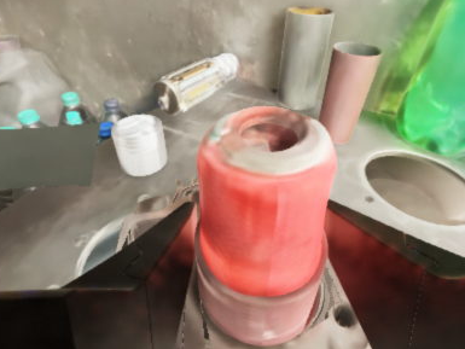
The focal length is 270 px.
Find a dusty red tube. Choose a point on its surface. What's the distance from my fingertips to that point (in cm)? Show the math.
Where the fingertips would meet: pixel (250, 213), depth ≈ 10.7 cm
Dusty red tube: pixel (350, 93), depth ≈ 26.3 cm
Forward = object depth − fingertip depth = 26.3 − 10.7 = 15.6 cm
Right of the fingertips ≈ 10.7 cm
Down from the fingertips ≈ -7.1 cm
Distance = √(forward² + right² + down²) = √(15.6² + 10.7² + (-7.1)²) = 20.2 cm
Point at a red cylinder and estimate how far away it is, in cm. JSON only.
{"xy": [269, 221], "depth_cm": 6.1}
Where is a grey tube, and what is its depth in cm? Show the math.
Position in the image: (301, 32)
Opposite edges: (298, 109), (311, 6)
Apparent size = √((311 − 298)² + (109 − 6)²) = 104 px
Physical size ≈ 12.8 cm
Depth = focal length × physical size / apparent size = 270 × 12.8 / 104 = 33.2 cm
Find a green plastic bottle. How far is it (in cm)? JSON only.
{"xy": [449, 89], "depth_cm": 25.1}
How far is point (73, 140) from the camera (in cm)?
14.8
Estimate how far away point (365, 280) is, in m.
0.075
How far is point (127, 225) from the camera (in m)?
0.128
